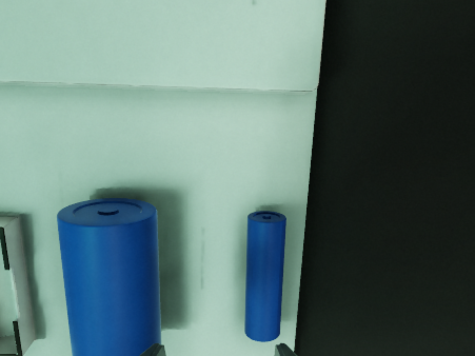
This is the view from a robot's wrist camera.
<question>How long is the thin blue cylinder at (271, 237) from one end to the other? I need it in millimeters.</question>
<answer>51</answer>
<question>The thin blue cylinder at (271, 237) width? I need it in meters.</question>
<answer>0.014</answer>
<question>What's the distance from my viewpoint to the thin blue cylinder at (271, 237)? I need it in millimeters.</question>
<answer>157</answer>
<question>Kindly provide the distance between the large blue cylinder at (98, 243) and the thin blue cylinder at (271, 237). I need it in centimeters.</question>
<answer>5.9</answer>
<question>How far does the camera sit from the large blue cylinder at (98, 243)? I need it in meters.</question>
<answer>0.136</answer>
